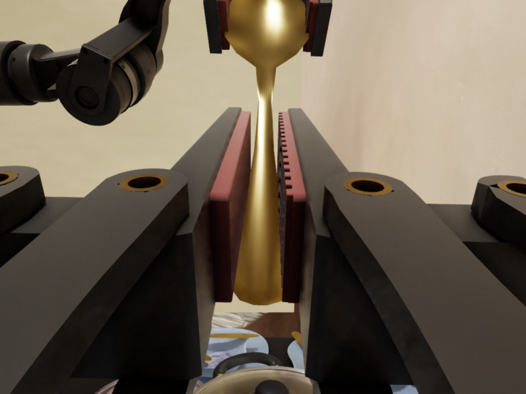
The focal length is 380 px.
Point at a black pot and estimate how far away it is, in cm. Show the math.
Pixel: (236, 361)
Edges: (214, 368), (276, 357)
Apparent size = sqrt((276 - 214)**2 + (368 - 357)**2) = 63 px
Real size ~ 9.7 cm
Depth = focal length * real size / apparent size = 380 * 9.7 / 63 = 58.5 cm
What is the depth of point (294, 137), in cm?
9.0
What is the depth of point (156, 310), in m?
0.049
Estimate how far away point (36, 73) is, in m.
0.424
